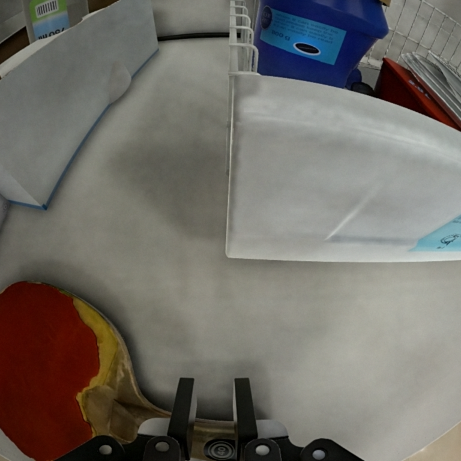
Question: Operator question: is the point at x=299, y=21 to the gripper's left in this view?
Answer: No.

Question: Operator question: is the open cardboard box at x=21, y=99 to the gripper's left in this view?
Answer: Yes.

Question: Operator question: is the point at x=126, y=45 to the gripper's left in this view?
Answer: Yes.

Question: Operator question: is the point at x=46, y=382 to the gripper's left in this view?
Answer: Yes.

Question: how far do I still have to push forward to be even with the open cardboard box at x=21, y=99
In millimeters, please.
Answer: About 31 millimeters along the axis.

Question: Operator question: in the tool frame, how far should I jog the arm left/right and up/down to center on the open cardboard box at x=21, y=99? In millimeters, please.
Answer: The gripper should go 141 millimeters left and 172 millimeters up.

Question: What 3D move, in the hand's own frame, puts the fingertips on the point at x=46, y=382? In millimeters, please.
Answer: Measured from the fingertips in the tool frame, the point at x=46, y=382 lies 118 millimeters left, 27 millimeters down and 9 millimeters forward.

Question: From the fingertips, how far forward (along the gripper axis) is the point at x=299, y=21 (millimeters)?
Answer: About 97 millimeters.

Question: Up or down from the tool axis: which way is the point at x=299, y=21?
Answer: For pointing at the point at x=299, y=21, the required vertical shift in gripper coordinates is up.

